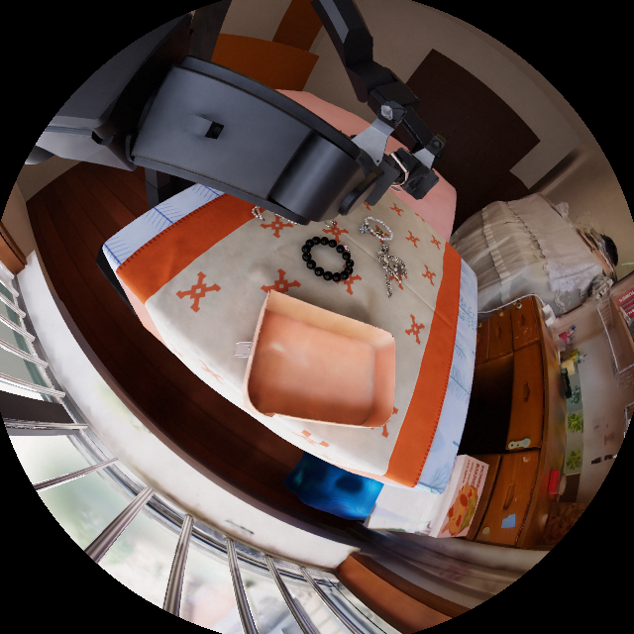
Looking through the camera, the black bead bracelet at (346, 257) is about 0.376 m away.
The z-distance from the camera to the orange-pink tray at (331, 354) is 0.303 m.
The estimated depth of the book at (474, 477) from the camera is 0.430 m.
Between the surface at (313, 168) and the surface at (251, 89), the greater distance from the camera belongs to the surface at (313, 168).
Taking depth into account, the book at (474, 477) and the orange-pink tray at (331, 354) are 0.616 m apart.
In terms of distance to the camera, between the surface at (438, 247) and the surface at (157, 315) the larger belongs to the surface at (438, 247).
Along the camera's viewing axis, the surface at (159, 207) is 0.287 m out.
